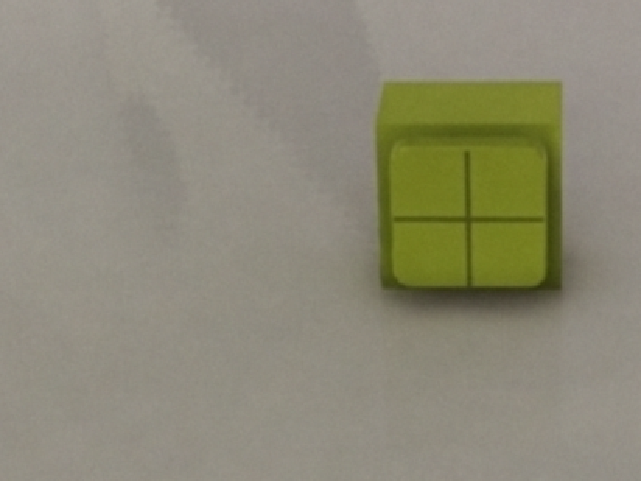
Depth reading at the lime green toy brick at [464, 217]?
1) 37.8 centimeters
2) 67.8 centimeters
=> 1
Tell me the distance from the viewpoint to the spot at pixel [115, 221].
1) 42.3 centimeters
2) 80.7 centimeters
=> 1
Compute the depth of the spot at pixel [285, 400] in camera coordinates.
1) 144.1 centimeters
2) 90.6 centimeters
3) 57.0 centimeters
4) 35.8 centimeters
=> 4
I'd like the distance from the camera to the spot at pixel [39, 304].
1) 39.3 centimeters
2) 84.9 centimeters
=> 1
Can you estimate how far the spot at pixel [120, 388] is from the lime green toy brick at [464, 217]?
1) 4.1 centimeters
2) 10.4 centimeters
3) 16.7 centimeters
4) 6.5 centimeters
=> 4
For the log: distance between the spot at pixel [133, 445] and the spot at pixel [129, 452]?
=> 0.2 centimeters
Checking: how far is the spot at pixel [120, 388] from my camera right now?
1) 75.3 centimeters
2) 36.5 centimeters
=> 2
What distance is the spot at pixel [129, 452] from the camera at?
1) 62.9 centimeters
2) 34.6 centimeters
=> 2
